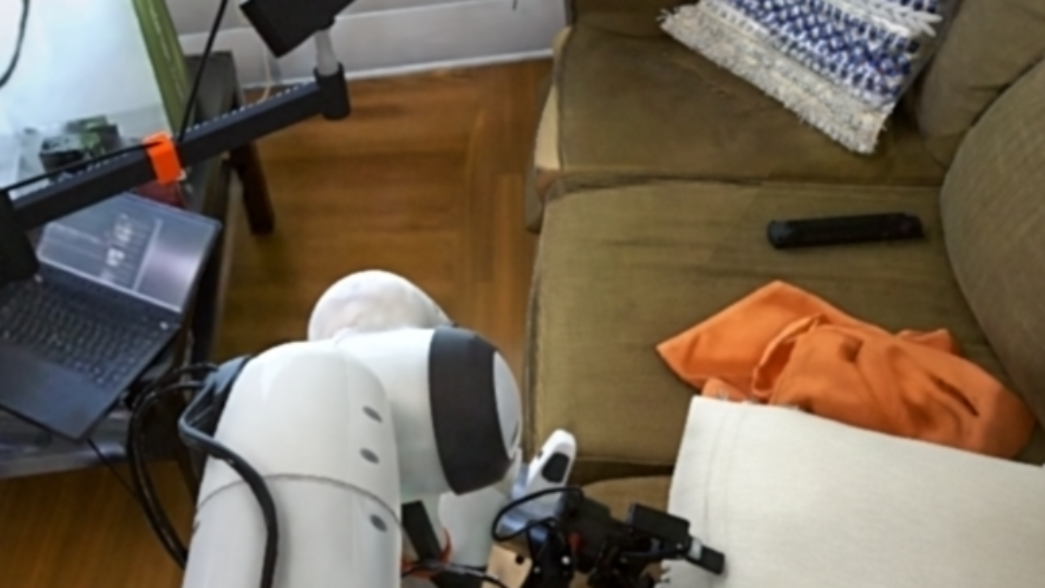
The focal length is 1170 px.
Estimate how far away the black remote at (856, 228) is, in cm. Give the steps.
Actual size ≈ 21.2 cm
Edge pixels: (767, 236), (921, 223)
Size in pixels = sqrt((921 - 767)^2 + (236 - 223)^2) = 155 px
Distance = focal length * actual size / size in pixels = 1170 * 21.2 / 155 = 160.0 cm
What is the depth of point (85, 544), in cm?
195.6
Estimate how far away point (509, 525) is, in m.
1.16
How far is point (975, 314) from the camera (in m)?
1.50
